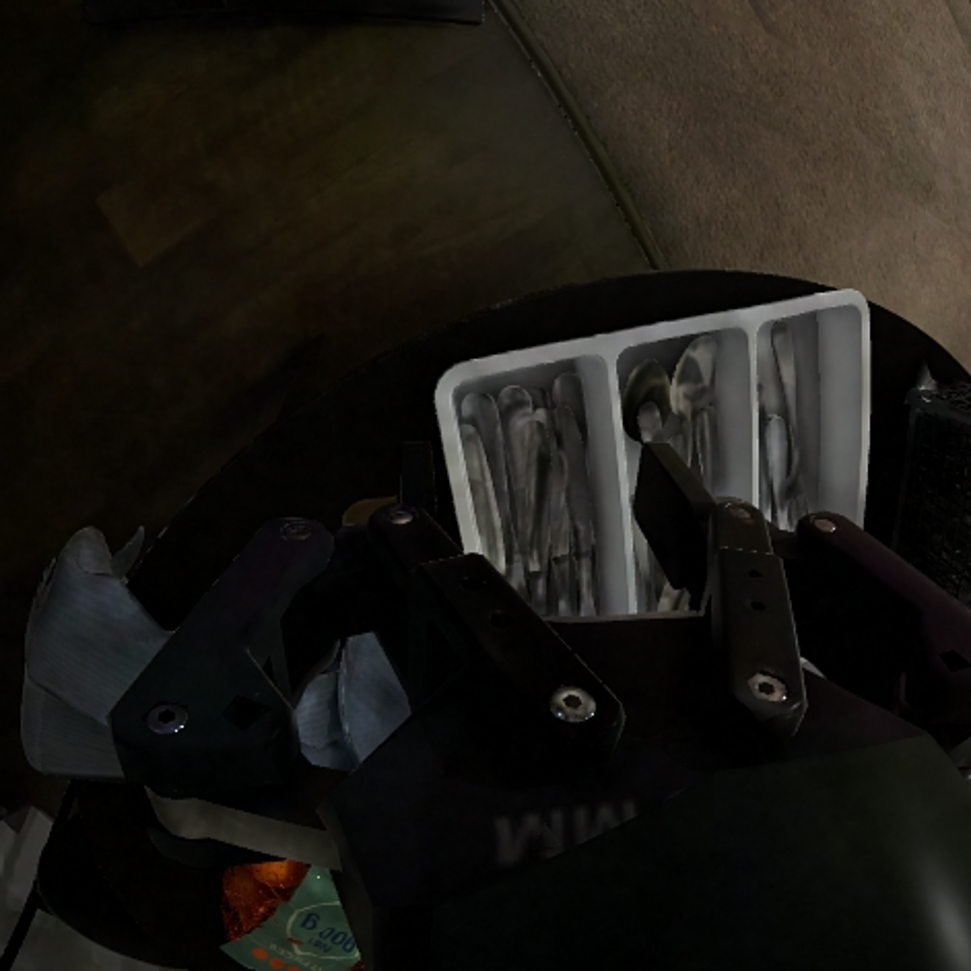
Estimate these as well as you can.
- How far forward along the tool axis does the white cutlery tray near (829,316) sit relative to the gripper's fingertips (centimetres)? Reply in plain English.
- 23.6 cm or so.
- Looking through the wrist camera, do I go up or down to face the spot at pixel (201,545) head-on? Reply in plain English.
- In the picture, down.
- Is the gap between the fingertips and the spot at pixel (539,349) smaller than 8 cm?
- no
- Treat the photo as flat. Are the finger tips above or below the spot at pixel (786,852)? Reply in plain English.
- The finger tips appear above the spot at pixel (786,852) in the photo.
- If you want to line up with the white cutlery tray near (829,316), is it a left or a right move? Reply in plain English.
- For the white cutlery tray near (829,316), it's right.
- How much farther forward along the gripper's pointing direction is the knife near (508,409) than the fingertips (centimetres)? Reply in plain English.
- About 21.8 cm, forward only.
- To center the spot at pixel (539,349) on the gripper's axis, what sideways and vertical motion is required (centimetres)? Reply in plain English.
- Aligning the claw with the spot at pixel (539,349) in the gripper frame takes 3.6 cm to the right and 1.6 cm down.
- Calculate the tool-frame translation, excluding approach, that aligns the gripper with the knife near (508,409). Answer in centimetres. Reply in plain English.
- It's 2.5 cm to the right and 6.1 cm down.
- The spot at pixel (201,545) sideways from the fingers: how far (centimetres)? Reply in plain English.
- 16.9 cm to the left, roughly.
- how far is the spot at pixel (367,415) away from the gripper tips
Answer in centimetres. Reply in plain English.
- The spot at pixel (367,415) is 23.7 cm away.
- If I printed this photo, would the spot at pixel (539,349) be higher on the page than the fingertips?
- Yes.
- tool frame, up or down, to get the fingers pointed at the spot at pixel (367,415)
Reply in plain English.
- In the end effector's frame, the vertical direction toward the spot at pixel (367,415) is down.
